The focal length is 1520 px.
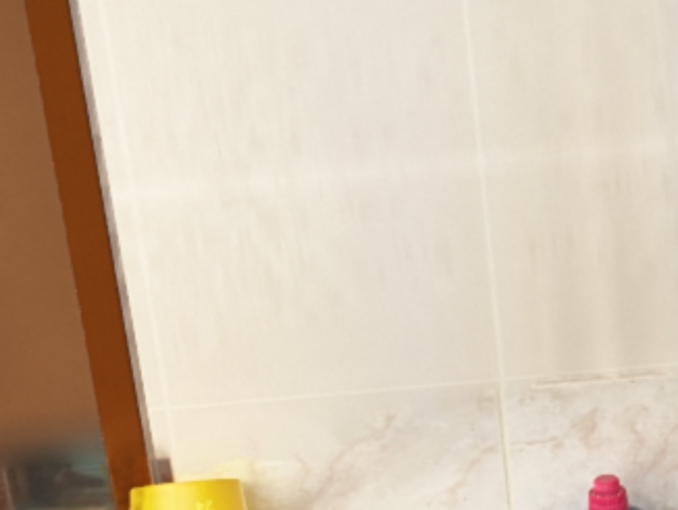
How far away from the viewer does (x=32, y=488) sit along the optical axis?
6.395 ft

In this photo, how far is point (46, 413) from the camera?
192.1 cm

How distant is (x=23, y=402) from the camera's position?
75.63 inches

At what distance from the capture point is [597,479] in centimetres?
177.3

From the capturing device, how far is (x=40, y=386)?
1913 mm

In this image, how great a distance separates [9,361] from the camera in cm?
190.9

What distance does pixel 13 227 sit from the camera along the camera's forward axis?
1.86 m

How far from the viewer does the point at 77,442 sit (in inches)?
75.85
